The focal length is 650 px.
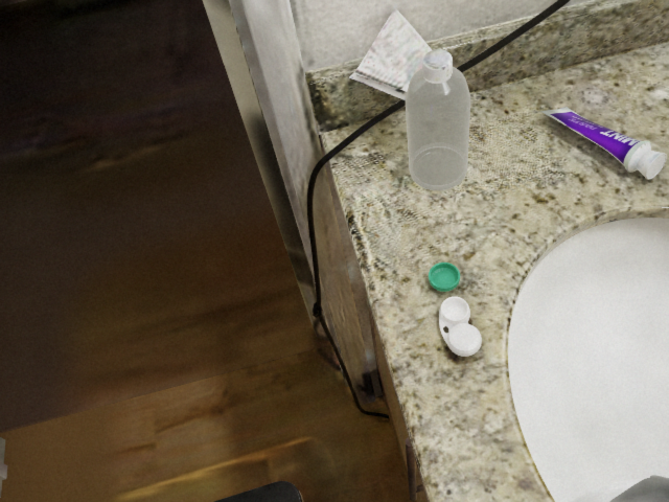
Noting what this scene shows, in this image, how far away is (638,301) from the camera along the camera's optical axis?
75.9cm

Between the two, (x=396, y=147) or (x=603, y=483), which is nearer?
(x=603, y=483)

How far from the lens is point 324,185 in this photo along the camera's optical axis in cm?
90.8

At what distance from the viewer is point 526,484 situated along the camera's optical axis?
544 millimetres

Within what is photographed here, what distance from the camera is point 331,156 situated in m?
0.78

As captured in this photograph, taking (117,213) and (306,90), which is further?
(117,213)

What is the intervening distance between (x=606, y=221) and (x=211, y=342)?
120.9cm

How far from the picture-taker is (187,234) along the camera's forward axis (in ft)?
6.32

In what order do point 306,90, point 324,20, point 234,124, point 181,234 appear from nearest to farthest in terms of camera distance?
1. point 324,20
2. point 306,90
3. point 181,234
4. point 234,124

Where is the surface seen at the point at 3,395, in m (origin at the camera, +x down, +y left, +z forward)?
(0.377, 0.862, 1.697)

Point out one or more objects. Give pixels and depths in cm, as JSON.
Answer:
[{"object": "black power cord", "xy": [389, 111], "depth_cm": 73.1}, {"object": "white paper label", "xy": [396, 37], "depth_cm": 71.6}, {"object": "small green cap", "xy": [446, 273], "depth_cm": 67.0}, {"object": "translucent bottle", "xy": [445, 136], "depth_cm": 66.2}]

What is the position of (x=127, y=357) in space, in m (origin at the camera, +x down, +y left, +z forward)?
(0.279, 0.546, 1.713)

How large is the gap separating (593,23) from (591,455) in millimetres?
493

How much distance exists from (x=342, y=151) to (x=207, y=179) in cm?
132.0

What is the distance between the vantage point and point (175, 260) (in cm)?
187.5

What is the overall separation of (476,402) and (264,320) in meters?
1.17

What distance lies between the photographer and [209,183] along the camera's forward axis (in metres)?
2.03

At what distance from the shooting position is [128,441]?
157.7 cm
